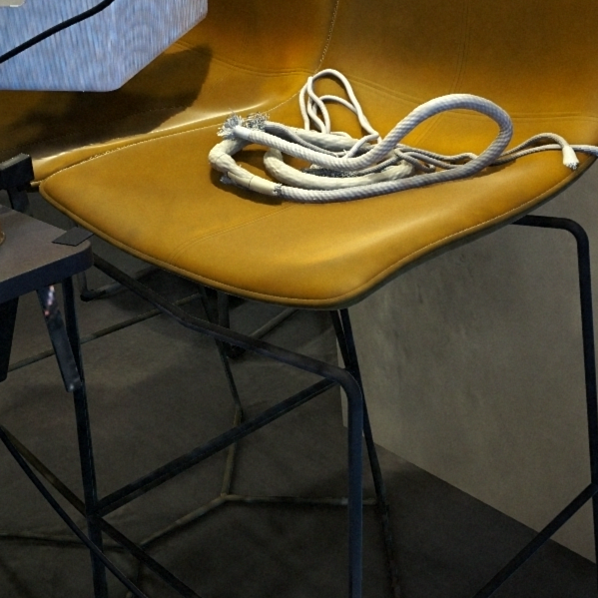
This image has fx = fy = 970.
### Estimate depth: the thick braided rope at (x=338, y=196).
37.5 in

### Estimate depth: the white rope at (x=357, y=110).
44.8 in

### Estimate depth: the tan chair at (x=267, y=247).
33.7 in

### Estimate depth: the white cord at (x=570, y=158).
36.4 in

